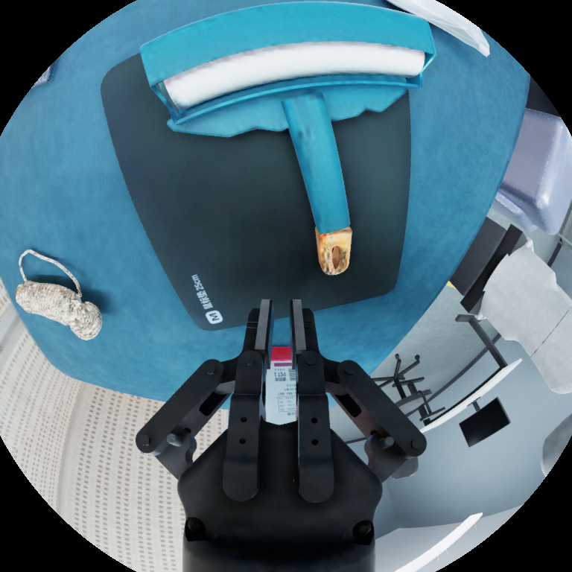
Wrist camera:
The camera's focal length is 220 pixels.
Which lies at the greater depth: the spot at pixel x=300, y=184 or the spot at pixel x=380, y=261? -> the spot at pixel x=380, y=261
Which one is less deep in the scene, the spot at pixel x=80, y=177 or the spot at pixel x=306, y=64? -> the spot at pixel x=306, y=64
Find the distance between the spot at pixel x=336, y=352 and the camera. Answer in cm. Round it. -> 33 centimeters
